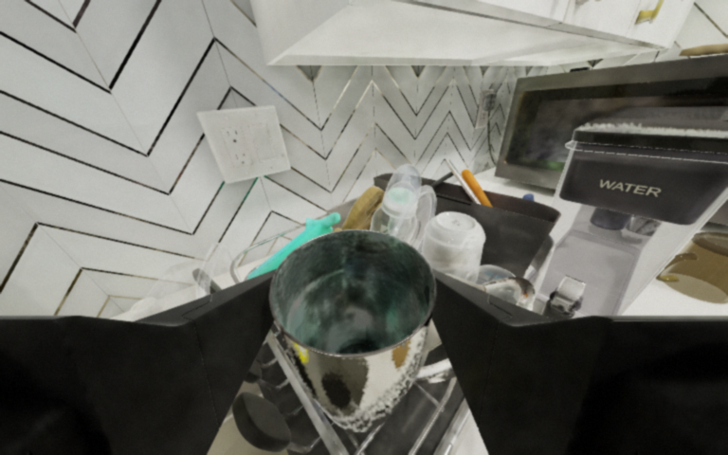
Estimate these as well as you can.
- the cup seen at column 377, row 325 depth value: 155 millimetres.
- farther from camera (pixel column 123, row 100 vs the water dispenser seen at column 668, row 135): Pixel column 123, row 100.
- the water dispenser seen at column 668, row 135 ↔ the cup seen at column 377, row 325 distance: 310 millimetres.
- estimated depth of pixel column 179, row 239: 404 millimetres.
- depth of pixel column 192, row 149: 365 millimetres.
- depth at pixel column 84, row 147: 300 millimetres.
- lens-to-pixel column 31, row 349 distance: 33 millimetres.
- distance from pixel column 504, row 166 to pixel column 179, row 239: 947 millimetres.
